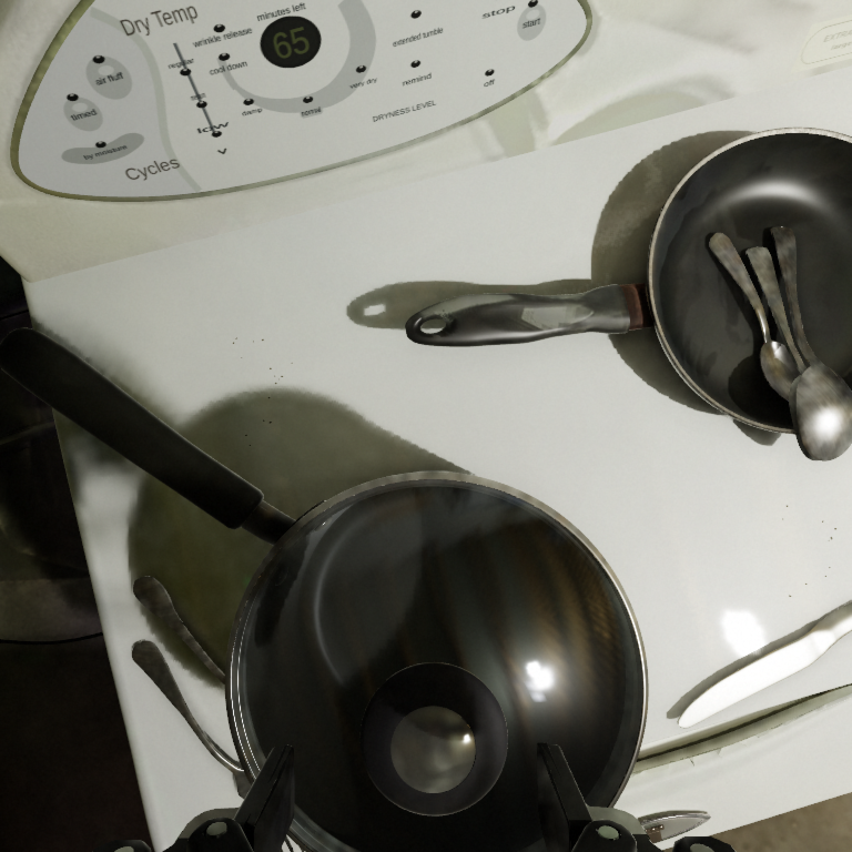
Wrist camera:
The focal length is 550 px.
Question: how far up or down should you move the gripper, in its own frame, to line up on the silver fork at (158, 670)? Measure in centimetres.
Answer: The up/down move of the end effector in its own frame that lines it up with the silver fork at (158, 670) is 4.4 cm down.

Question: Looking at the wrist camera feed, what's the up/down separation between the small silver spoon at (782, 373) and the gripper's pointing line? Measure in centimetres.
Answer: Shift 15.8 cm up to line up.

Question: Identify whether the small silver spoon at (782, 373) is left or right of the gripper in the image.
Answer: Hmm, right.

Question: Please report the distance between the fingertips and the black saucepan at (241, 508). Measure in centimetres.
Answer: Close to 14.0 cm.

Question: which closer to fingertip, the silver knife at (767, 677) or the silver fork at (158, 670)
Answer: The silver fork is nearest.

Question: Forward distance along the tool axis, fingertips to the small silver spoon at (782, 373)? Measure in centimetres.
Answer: 19.9 cm from the fingertips.

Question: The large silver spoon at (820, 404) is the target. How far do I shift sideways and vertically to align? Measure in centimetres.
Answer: Go 24.9 cm to the right and 13.2 cm up.

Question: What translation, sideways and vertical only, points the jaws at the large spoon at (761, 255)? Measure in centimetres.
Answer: Slide 24.0 cm to the right and 24.2 cm up.

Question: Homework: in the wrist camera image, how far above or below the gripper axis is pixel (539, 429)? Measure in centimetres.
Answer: Just 11.9 cm up.

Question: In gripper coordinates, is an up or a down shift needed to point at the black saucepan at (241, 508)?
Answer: To aim directly at the black saucepan at (241, 508), the end effector must shift, in its own frame, up.

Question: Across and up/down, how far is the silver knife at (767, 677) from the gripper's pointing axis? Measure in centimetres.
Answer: The alignment correction needed for the silver knife at (767, 677) in gripper coordinates is 23.3 cm to the right and 4.9 cm down.

